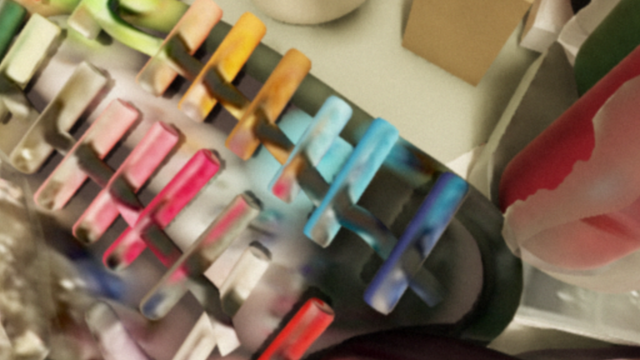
distance from the pink bar seen at x=93, y=218 to the light blue bar seen at x=319, y=228 is roughly 3.6 inches
Point x=288, y=143 lies at a distance from point x=376, y=196 of about 1.6 inches.
In camera coordinates, point x=560, y=14 has a depth of 8.0 inches.
The depth of the pink bar seen at x=93, y=218 is 6.8 inches.
Point x=89, y=240 and point x=455, y=350 are 5.7 inches apart.
Measured from the camera, the light blue bar seen at x=319, y=228 is 5.8 inches away.
Point x=326, y=239 and point x=560, y=14 are 6.1 inches apart.
Point x=288, y=143 lies at roughly 6.1 inches from the camera.
